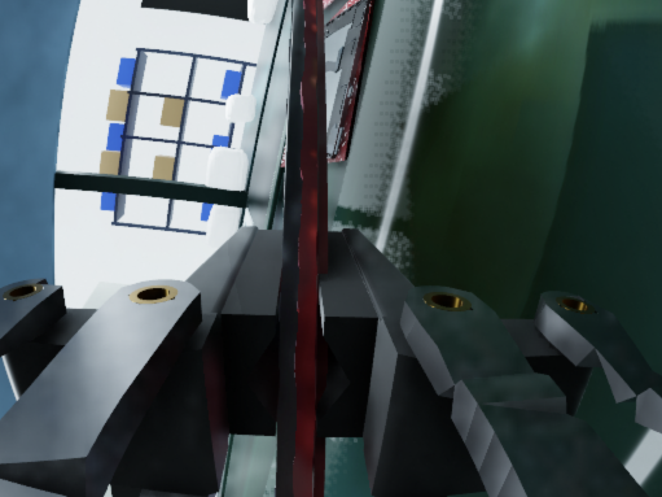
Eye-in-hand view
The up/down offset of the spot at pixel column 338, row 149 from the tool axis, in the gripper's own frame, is three centimetres up.
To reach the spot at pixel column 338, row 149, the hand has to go right.
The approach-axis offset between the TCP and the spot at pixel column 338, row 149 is twenty-nine centimetres.
